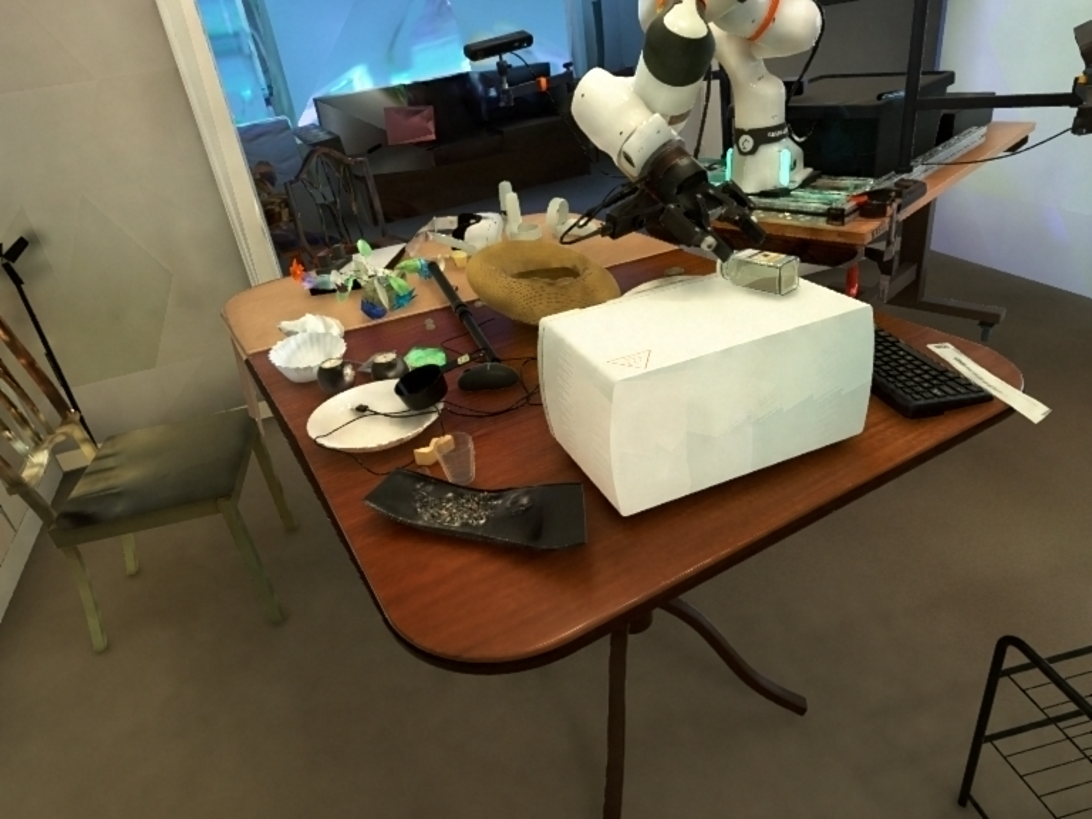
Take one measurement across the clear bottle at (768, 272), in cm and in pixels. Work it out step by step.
True size ~ 11.0 cm
Opposite edges: (716, 264), (798, 278)
Apparent size = sqrt((798 - 716)**2 + (278 - 264)**2) = 83 px
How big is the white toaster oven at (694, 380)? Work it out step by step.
True size ~ 42.5 cm
Opposite edges: (550, 429), (872, 320)
Apparent size = sqrt((872 - 550)**2 + (429 - 320)**2) = 340 px
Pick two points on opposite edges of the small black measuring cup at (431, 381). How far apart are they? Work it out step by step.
True size ~ 15.6 cm
Opposite edges: (402, 401), (483, 347)
Apparent size = sqrt((483 - 402)**2 + (401 - 347)**2) = 97 px
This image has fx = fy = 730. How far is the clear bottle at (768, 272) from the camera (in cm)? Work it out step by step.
Distance = focal length * true size / apparent size = 730 * 11.0 / 83 = 96.7 cm
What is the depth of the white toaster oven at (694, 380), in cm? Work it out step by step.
Distance = focal length * true size / apparent size = 730 * 42.5 / 340 = 91.2 cm
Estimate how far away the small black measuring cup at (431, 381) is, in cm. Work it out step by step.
Distance = focal length * true size / apparent size = 730 * 15.6 / 97 = 117.4 cm
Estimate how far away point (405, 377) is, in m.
1.214
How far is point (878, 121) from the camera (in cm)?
167.4
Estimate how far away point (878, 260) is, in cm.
162.1
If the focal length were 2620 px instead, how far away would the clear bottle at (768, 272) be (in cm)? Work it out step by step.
Distance = focal length * true size / apparent size = 2620 * 11.0 / 83 = 347.2 cm
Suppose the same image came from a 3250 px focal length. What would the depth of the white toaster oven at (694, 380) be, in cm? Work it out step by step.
Distance = focal length * true size / apparent size = 3250 * 42.5 / 340 = 406.2 cm
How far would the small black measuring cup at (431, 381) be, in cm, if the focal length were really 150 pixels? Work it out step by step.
Distance = focal length * true size / apparent size = 150 * 15.6 / 97 = 24.1 cm
